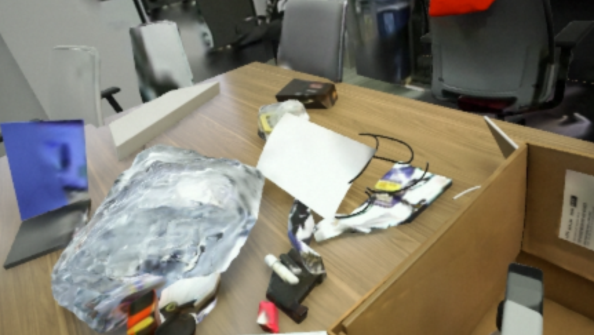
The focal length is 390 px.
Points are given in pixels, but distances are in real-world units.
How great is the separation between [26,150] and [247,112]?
71.6 centimetres

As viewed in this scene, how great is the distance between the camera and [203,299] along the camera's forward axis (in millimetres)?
665

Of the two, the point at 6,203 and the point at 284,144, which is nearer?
the point at 284,144

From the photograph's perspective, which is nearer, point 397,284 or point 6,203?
point 397,284

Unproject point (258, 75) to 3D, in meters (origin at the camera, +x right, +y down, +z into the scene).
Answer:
(-0.186, -0.448, 1.883)

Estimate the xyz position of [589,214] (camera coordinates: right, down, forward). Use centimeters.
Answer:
(35.4, 5.7, 46.4)

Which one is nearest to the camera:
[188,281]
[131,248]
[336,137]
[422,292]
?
[422,292]

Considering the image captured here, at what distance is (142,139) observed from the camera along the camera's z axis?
139.8cm

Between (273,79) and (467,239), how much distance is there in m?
1.474

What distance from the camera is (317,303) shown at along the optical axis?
665mm

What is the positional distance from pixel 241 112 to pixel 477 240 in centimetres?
118.4

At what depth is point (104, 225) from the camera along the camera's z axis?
0.615m

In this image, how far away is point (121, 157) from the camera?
1.332m

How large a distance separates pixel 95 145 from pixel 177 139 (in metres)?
0.363

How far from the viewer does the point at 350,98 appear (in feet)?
4.621

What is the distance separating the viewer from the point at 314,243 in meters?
0.795

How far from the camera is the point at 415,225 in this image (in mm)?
781
